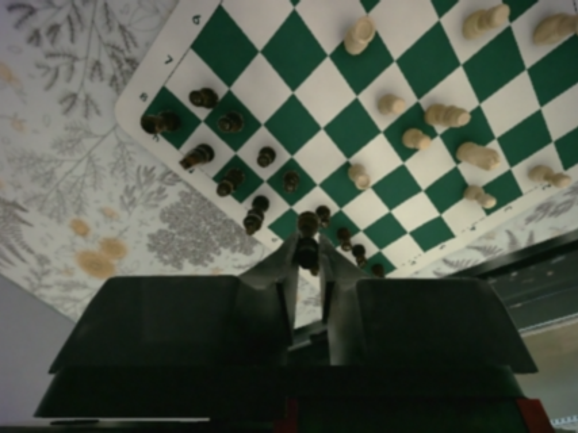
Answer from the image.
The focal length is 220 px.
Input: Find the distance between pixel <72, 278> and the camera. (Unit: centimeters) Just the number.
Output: 31.5
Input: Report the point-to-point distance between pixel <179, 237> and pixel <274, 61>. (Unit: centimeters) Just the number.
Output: 20.7
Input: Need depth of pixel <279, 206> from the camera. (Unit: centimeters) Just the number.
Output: 23.5
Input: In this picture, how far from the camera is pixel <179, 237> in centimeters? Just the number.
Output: 26.9
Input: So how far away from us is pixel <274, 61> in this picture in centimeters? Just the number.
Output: 17.5
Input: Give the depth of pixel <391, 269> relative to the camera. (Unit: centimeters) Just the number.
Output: 26.5
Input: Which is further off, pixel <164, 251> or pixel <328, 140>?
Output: pixel <164, 251>
